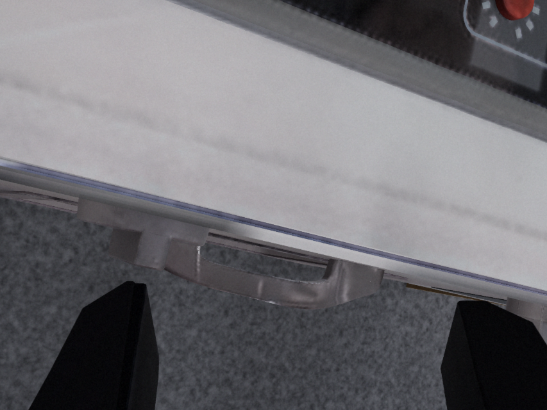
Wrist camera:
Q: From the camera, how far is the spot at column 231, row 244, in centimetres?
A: 56.6cm.
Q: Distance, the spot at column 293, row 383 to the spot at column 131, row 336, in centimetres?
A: I'd say 82.5cm.
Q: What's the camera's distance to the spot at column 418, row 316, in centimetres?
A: Depth: 100.2cm.
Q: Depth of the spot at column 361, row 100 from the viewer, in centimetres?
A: Somewhere near 19.7cm.
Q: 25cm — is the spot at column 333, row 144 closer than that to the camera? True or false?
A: true
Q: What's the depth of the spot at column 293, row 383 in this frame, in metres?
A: Somewhere near 0.919m.
